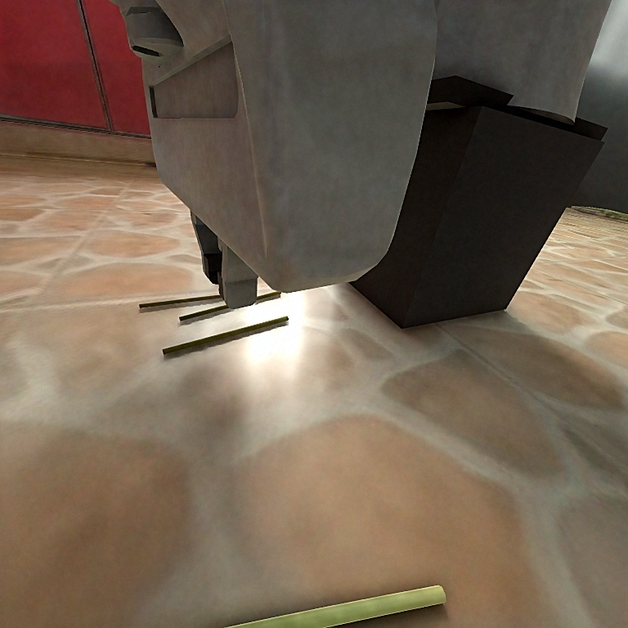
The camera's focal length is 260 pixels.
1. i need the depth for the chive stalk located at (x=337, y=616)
The depth is 3.0 inches.
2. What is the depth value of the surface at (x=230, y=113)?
2.9 inches, roughly.
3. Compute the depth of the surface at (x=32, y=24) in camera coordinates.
I'd say 26.3 inches.
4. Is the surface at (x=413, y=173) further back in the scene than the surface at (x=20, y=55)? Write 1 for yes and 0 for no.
0
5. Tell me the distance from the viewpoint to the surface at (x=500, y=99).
The camera is 6.0 inches from the surface at (x=500, y=99).
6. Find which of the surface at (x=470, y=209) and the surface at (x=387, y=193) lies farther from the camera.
the surface at (x=470, y=209)
